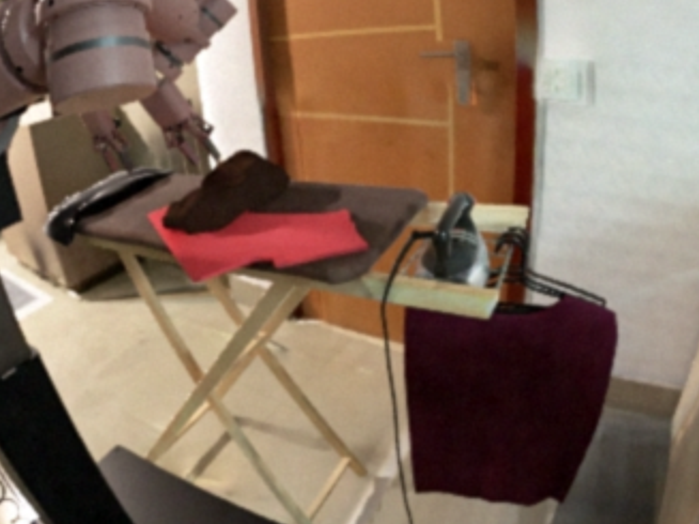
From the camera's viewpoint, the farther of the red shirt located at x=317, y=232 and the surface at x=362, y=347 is the surface at x=362, y=347.
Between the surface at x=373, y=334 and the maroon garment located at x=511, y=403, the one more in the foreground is the maroon garment located at x=511, y=403.
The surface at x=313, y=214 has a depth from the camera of 0.95 m.
